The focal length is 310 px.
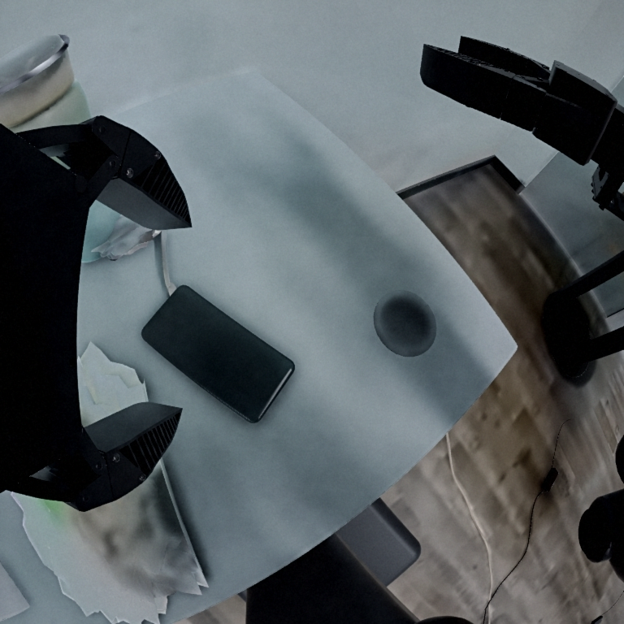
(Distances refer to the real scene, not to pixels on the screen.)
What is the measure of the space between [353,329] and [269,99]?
38.2cm

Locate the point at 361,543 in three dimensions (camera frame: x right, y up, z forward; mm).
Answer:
(128, -593, 640)

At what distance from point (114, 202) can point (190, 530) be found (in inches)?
9.59

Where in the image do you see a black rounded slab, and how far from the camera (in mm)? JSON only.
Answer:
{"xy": [223, 344], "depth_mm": 253}

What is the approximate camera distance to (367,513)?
67.3cm

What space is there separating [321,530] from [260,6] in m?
0.685

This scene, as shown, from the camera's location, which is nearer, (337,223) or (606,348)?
(337,223)

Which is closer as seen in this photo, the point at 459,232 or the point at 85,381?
the point at 85,381

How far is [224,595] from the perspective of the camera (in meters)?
0.180

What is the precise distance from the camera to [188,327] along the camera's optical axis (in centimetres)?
25.3

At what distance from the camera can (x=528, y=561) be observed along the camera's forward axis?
2.787ft

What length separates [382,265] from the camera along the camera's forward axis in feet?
1.056

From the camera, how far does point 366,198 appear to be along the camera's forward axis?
0.354 m

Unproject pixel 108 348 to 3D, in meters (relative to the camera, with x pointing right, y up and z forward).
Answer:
(-0.184, -0.033, 0.241)

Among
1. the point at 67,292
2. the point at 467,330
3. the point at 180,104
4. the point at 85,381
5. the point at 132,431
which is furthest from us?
the point at 180,104

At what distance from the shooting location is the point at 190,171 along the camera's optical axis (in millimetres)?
328

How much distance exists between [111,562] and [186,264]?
286 millimetres

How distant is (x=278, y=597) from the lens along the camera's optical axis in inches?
10.67
